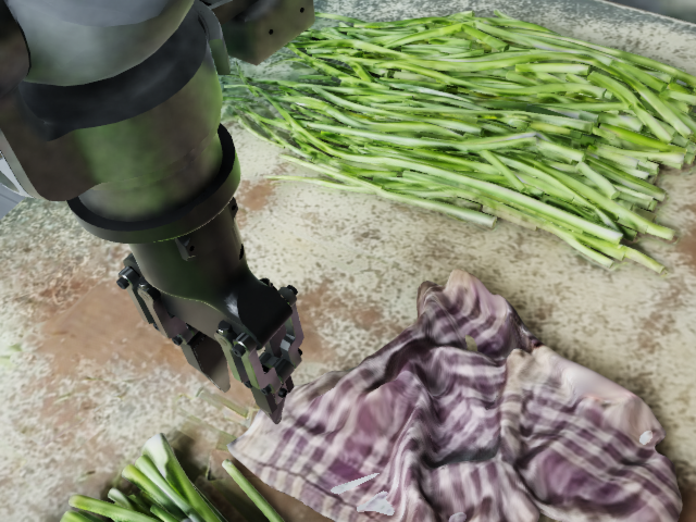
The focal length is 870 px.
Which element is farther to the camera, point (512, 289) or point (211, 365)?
point (512, 289)

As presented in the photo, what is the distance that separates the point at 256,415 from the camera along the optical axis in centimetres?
53.8

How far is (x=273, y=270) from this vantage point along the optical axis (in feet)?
2.02

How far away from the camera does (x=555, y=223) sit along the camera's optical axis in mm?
603

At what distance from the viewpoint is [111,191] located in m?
0.33

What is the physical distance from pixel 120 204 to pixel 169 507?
22.1 cm

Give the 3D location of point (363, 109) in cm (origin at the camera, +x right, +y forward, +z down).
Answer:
(1.2, 68.1, -11.9)

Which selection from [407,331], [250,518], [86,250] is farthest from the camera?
[86,250]

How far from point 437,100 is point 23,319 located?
0.35 metres

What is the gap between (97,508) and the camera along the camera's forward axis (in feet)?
1.60

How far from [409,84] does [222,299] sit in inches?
14.46

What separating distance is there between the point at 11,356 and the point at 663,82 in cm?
50.8

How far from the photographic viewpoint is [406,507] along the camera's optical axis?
0.48 metres

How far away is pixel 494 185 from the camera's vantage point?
612 mm

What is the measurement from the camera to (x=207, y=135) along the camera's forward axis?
32.5 cm

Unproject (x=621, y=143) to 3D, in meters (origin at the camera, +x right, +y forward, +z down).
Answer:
(0.201, 0.637, -0.087)

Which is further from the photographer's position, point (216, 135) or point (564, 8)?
point (564, 8)

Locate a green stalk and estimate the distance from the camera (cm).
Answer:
(394, 139), 65.2 cm
